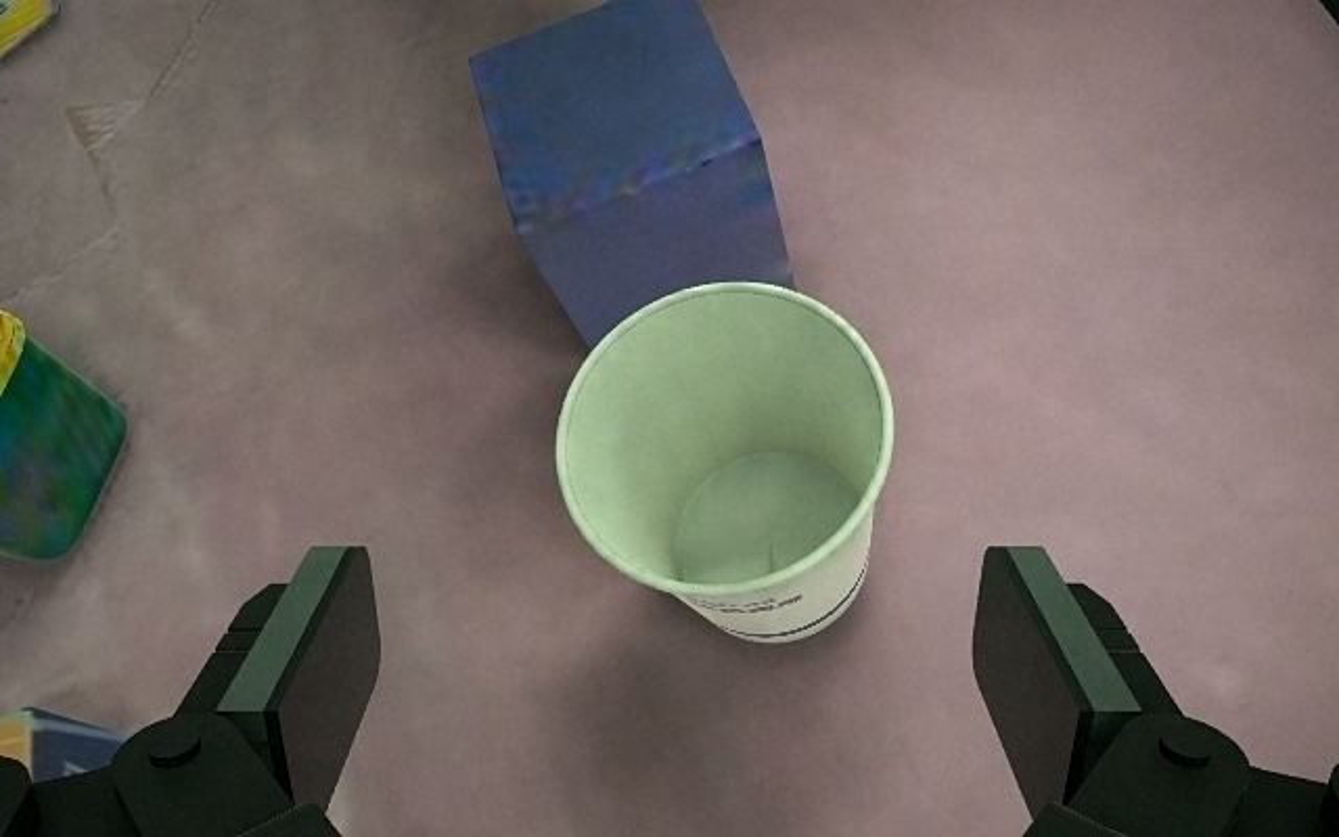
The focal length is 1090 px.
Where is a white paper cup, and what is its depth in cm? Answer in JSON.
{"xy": [756, 455], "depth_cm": 31.6}
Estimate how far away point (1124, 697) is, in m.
0.118
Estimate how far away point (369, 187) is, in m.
0.405
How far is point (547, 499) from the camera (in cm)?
33.5
